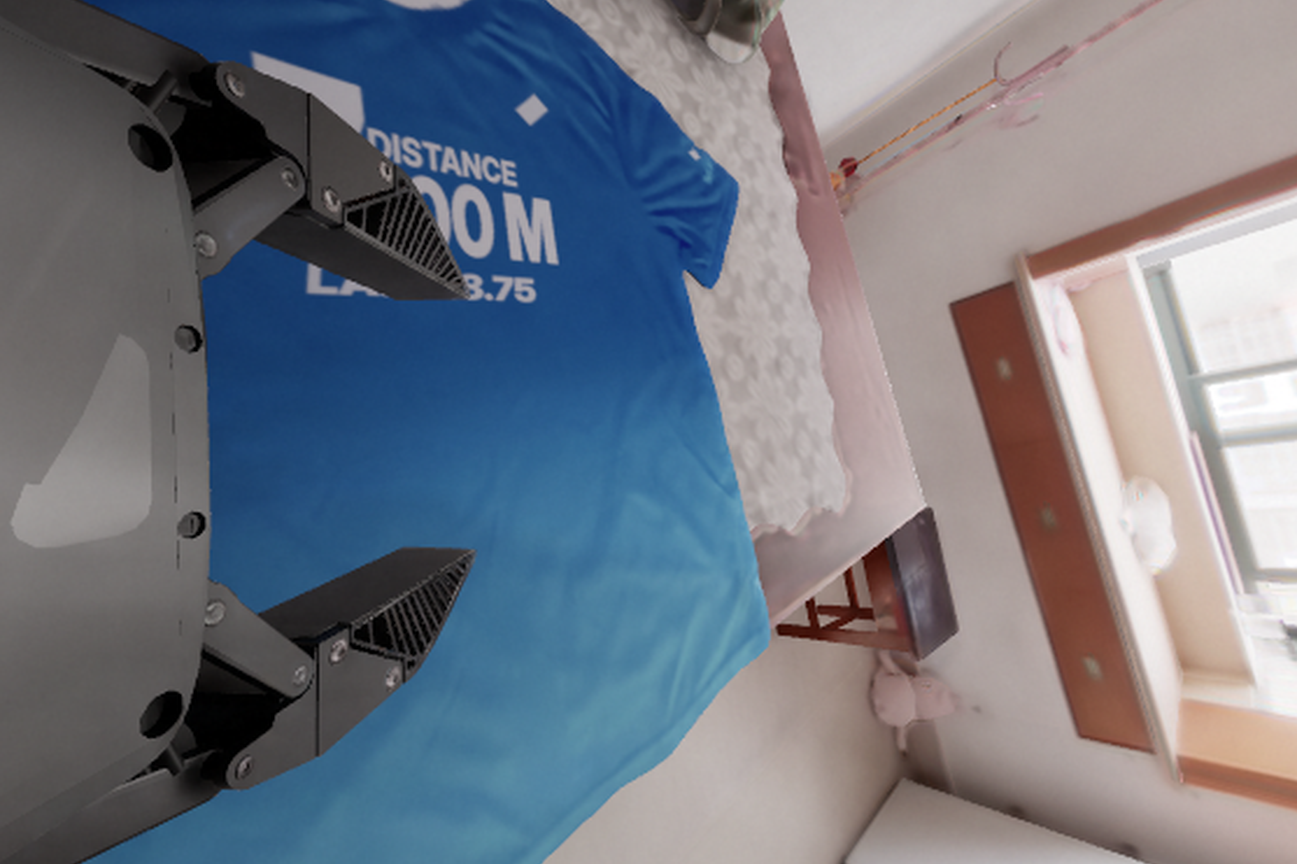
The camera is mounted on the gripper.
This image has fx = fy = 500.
What would the wooden window sill drawers at x=1002, y=359 measure tip to tip? A rough figure will do. Answer in a sentence.
Judging from the image, the wooden window sill drawers at x=1002, y=359 are about 1.5 m long.
What's the distance to the dark wooden stool at x=897, y=615 from the camera position? A rough figure will do. Answer in a sentence.
From the viewpoint of this photo, the dark wooden stool at x=897, y=615 is 1.4 m away.
How far is the dark wooden stool at x=897, y=615 away from the wooden window sill drawers at x=1002, y=359? A rough figure will do. Answer in a sentence.
As the crow flies, the dark wooden stool at x=897, y=615 to the wooden window sill drawers at x=1002, y=359 is 0.9 m.
